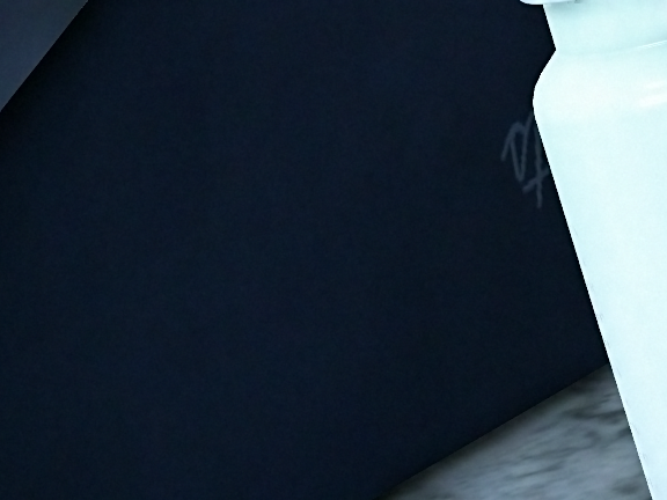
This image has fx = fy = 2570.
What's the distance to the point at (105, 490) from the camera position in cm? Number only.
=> 41.4
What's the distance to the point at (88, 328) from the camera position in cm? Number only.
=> 41.2
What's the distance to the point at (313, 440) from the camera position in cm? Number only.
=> 43.9
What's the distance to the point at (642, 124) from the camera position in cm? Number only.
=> 34.3
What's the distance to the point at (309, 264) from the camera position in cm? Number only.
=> 43.6
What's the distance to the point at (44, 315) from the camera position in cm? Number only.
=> 40.7
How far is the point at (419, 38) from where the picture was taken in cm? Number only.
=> 44.6
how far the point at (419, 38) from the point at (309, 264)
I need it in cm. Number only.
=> 4.4
